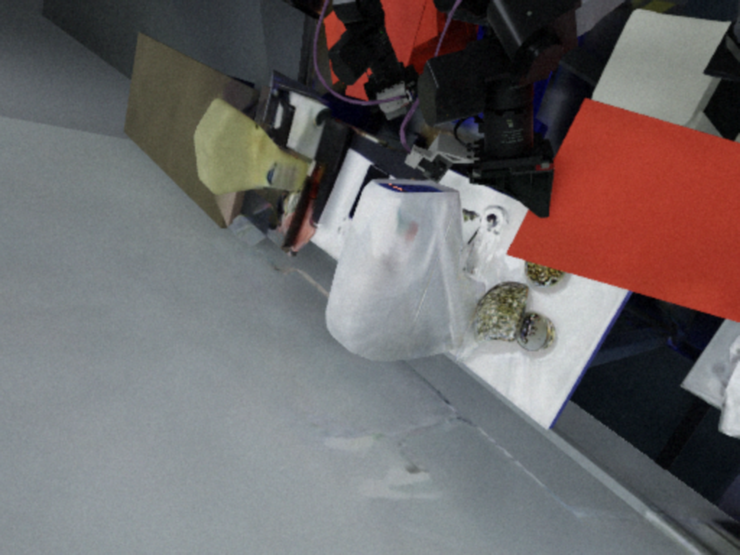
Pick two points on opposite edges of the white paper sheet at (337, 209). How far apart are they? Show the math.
True span ≈ 32.2 cm
Edge pixels: (323, 249), (358, 153)
Apparent span = sqrt((358 - 323)^2 + (249 - 153)^2) = 102 px
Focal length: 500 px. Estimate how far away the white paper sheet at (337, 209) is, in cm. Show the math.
Depth = focal length * true span / apparent span = 500 * 32.2 / 102 = 157.8 cm
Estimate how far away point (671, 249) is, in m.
0.653
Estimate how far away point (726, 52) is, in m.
0.801
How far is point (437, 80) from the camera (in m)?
0.508
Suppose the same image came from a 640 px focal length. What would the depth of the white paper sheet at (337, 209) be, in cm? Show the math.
Depth = focal length * true span / apparent span = 640 * 32.2 / 102 = 202.0 cm
